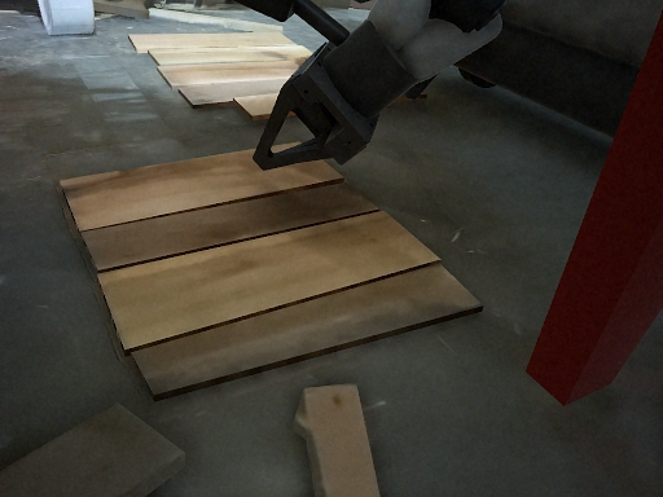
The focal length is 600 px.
**Tell me the distance between the camera and pixel (632, 281).
(A) 391mm
(B) 271mm**
B

**Does the gap between the lens and the light wooden slat near (191, 73) exceed 300mm?
(A) No
(B) Yes**
B

**How far would I have to move to get from the light wooden slat near (191, 73) to pixel (295, 295) in a straight line?
(A) 113mm
(B) 58mm
(C) 222mm
(D) 434mm**
D

**How far off is pixel (97, 440) from whoever took this picture?
(A) 525mm
(B) 56mm
(C) 250mm
(D) 119mm**
C

**Tell me if pixel (237, 161) is beyond 820mm from the camera.
(A) Yes
(B) No**
B

**depth of pixel (295, 295)
(A) 377mm
(B) 575mm
(C) 879mm
(D) 247mm**
A

**What's the range from the camera to pixel (571, 277)?
(A) 1176mm
(B) 298mm
(C) 592mm
(D) 2335mm**
B

